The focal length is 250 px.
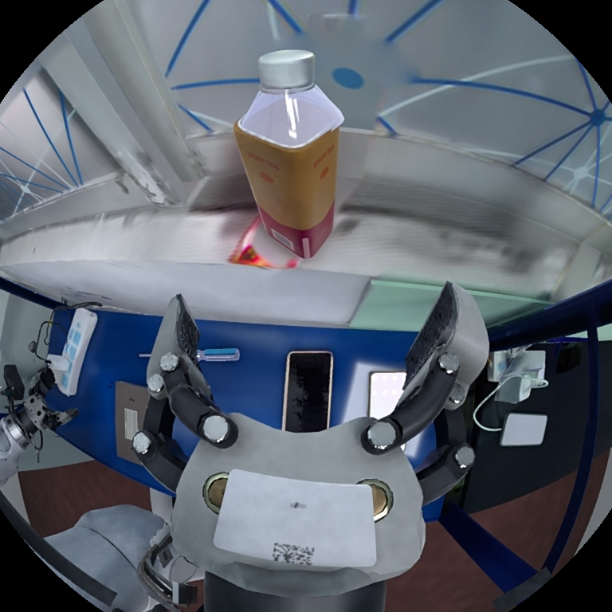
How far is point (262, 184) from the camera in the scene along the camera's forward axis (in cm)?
16.6

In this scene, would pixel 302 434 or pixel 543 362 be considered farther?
pixel 543 362

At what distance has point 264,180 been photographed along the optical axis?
0.159m

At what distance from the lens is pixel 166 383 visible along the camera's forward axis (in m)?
0.073

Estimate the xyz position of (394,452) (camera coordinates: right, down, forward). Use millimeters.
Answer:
(25, 41, 60)

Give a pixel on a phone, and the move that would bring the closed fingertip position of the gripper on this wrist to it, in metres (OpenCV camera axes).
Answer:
(307,374), offset (0.001, 0.133, 0.303)

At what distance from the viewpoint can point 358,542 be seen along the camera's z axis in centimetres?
4.4

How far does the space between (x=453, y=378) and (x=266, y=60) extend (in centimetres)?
15.9

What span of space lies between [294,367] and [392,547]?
1.311 feet

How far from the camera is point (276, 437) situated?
64 millimetres

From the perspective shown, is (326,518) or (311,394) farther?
(311,394)

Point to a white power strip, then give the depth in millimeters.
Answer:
(65, 386), 424 millimeters

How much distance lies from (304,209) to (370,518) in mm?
171

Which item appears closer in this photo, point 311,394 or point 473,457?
point 473,457

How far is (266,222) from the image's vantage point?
22.4cm

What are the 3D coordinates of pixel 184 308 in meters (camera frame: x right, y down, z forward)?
(-0.055, 0.001, 0.105)

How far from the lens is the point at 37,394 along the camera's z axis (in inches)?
11.28

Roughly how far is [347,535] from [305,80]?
18.4 centimetres

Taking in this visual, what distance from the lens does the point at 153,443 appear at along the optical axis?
0.219ft

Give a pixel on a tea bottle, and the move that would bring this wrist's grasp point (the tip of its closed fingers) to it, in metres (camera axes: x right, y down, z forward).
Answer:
(299, 119), offset (-0.005, -0.086, -0.019)
